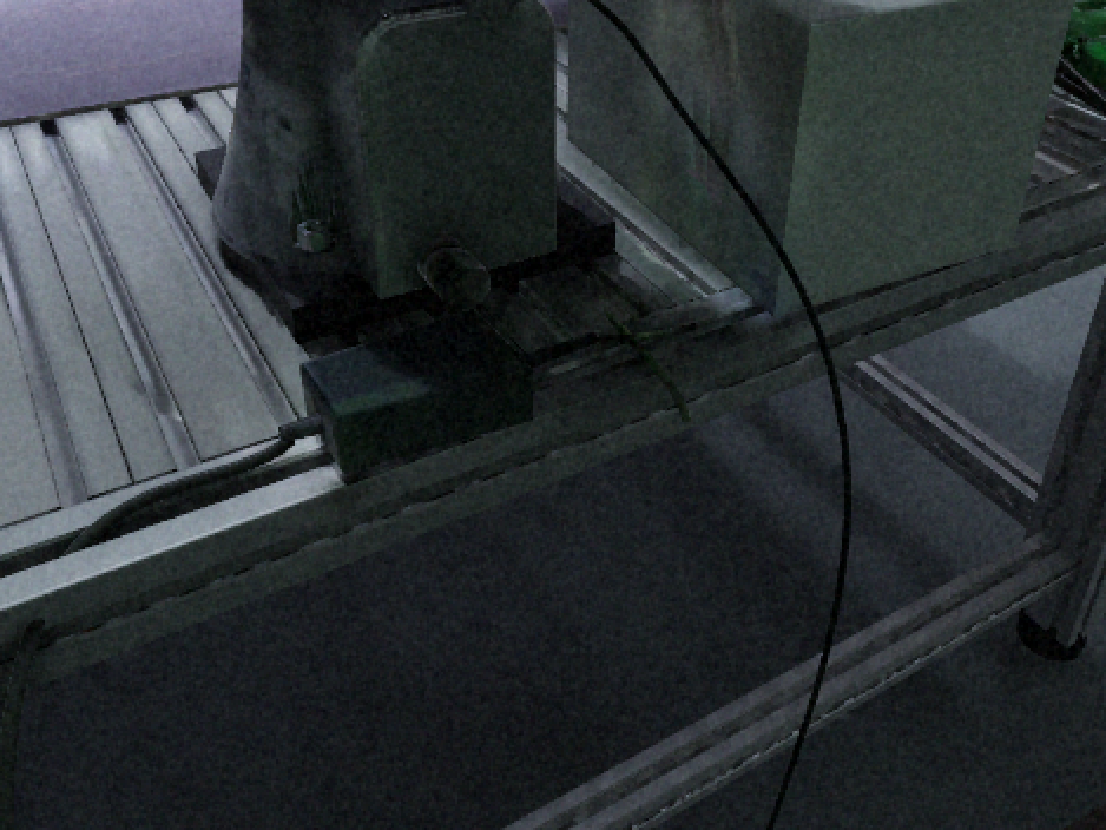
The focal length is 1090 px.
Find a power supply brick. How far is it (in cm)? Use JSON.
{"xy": [371, 390], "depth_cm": 45.3}
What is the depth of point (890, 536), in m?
1.461
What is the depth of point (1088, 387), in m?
1.143
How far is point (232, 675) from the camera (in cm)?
123.9
